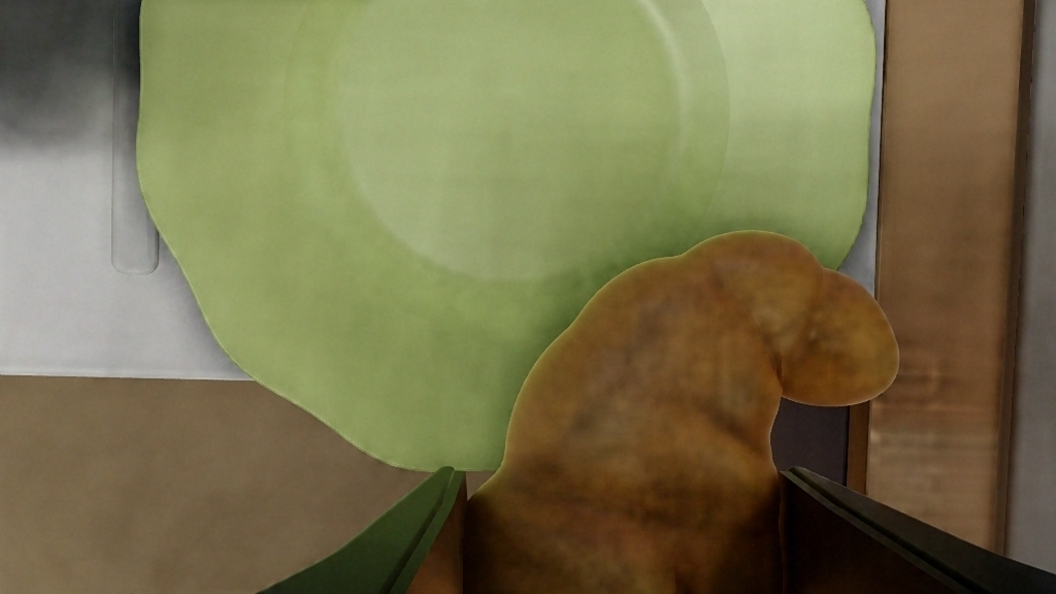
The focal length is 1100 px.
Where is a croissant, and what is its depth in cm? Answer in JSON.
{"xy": [634, 512], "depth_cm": 10.3}
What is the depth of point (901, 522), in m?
0.087
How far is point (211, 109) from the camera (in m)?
0.145
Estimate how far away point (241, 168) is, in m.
0.146
